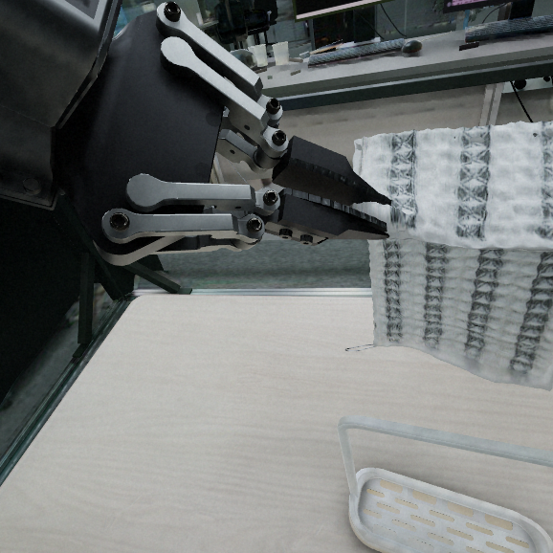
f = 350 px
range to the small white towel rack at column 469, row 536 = 30.6 centimetres
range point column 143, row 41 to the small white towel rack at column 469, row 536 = 42.3 centimetres
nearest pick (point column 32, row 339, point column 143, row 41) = point column 143, row 41
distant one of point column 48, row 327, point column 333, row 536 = point column 48, row 327
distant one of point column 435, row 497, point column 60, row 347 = point column 60, row 347
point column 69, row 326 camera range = 163.1 centimetres
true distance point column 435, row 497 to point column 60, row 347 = 163.4 centimetres
